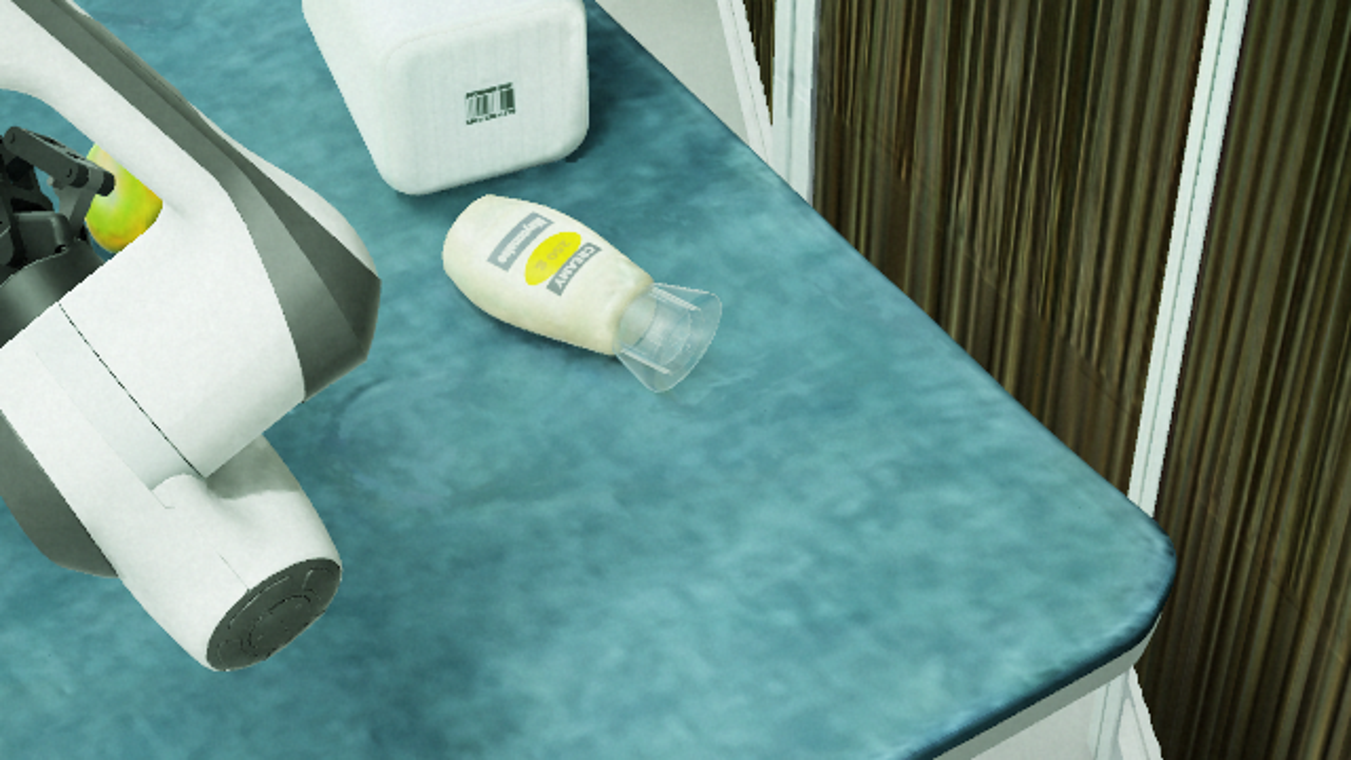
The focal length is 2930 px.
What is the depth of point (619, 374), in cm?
164.2
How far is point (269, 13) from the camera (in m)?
1.854
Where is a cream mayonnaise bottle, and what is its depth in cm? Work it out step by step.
Pixel: (541, 277)
Edges: (516, 326), (570, 217)
Apparent size = √((570 - 516)² + (326 - 217)²) = 122 px
Actual size ≈ 7.2 cm
Distance = focal length · actual size / apparent size = 2930 · 7.2 / 122 = 172.9 cm
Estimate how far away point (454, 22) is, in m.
1.651
